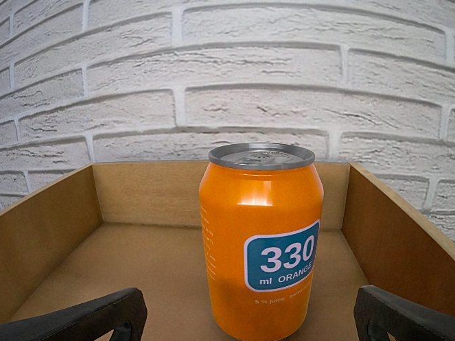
Query: Does the end effector need a leftward or rightward shift to align with pixel (106, 73)?
(A) left
(B) right
Result: (A)
Query: Does the end effector need a leftward or rightward shift to align with pixel (376, 139)?
(A) right
(B) left
Result: (A)
Query: Does the end effector need a leftward or rightward shift to align with pixel (185, 286)?
(A) right
(B) left
Result: (B)
Query: Would the orange soda can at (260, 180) remain out ahead of the end effector after it moves 0.022 metres forward?
(A) No
(B) Yes
Result: (B)
